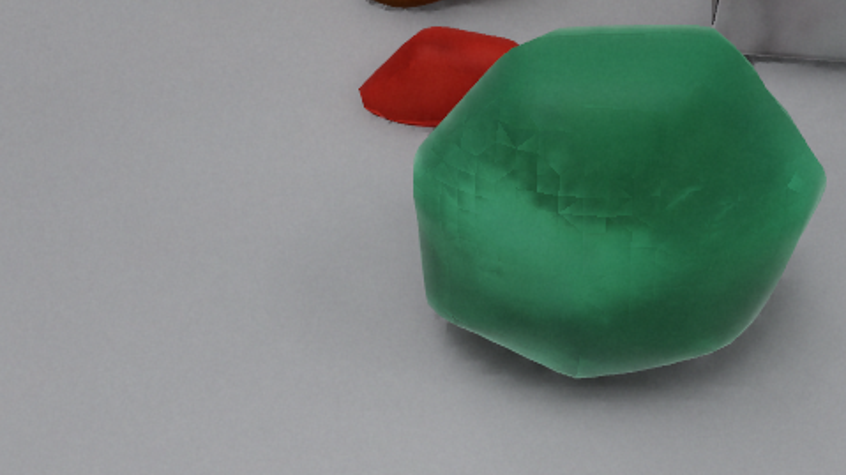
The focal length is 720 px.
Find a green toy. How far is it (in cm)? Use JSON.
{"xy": [536, 219], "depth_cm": 12.9}
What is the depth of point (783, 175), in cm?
13.3
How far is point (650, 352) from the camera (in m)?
0.154
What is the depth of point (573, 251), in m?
0.131
